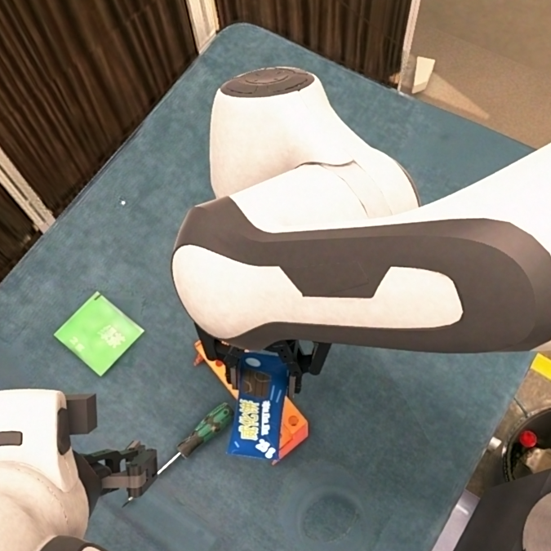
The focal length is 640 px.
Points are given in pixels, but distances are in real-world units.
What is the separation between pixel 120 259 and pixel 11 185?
0.652 metres

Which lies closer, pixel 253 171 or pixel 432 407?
pixel 253 171

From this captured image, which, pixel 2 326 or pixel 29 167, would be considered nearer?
pixel 2 326

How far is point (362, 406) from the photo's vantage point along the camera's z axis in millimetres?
846

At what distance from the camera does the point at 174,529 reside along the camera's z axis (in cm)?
79.6

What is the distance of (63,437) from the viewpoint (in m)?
0.437

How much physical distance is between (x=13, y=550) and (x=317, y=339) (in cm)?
19.4

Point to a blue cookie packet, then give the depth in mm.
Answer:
(264, 382), 659 mm

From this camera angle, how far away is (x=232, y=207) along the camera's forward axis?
15.03 inches

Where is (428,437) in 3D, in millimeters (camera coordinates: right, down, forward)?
(198, 210, 827)

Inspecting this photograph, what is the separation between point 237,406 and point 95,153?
1087 mm

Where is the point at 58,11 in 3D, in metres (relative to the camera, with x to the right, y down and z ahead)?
(-0.404, -0.492, 1.178)

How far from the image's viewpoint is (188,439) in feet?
2.694

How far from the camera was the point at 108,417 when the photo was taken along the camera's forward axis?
0.855 meters

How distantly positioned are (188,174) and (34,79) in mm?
489

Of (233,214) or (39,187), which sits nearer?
(233,214)

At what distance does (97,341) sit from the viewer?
89.1 centimetres

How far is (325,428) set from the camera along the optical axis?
0.837 meters

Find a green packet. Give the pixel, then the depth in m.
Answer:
(103, 344), 0.889 m
